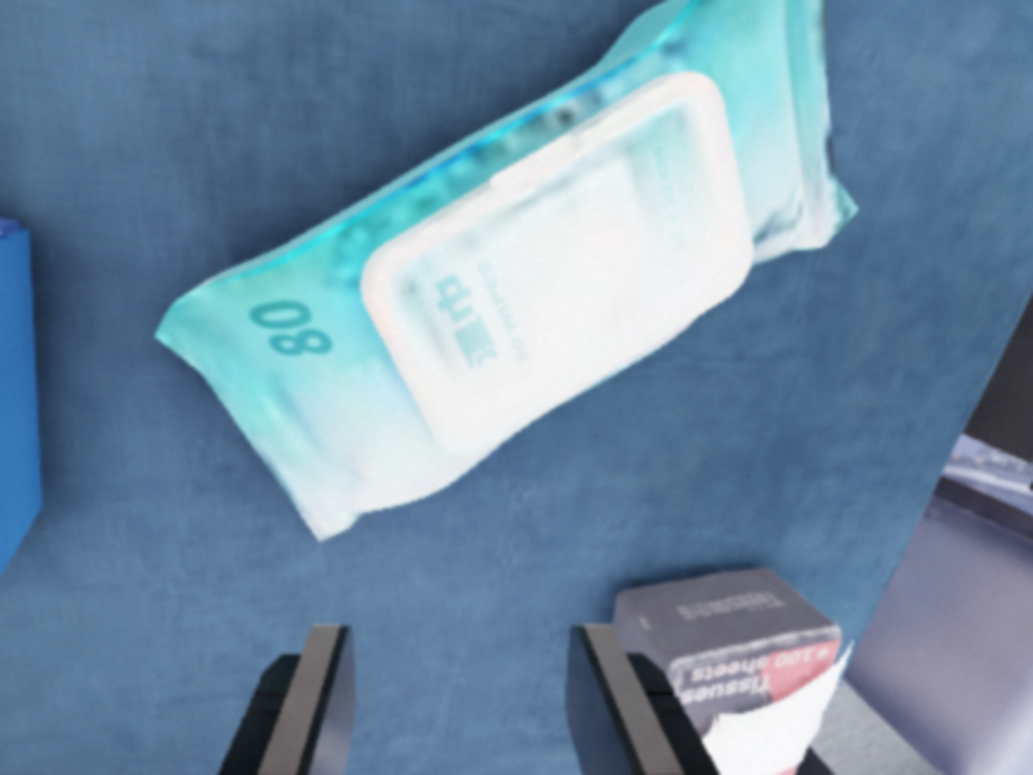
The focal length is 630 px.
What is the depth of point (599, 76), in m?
0.158
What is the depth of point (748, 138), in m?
0.166
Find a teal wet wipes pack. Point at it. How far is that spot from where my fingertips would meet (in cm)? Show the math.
Where the fingertips would meet: at (462, 685), depth ≈ 11.4 cm
Teal wet wipes pack: at (677, 121), depth ≈ 15.5 cm
Ahead = object depth - fingertip depth = 15.5 - 11.4 = 4.1 cm
Right of the fingertips ≈ 5.5 cm
Down from the fingertips ≈ -12.3 cm
Distance = √(ahead² + right² + down²) = √(4.1² + 5.5² + (-12.3)²) = 14.1 cm
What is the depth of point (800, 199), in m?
0.189
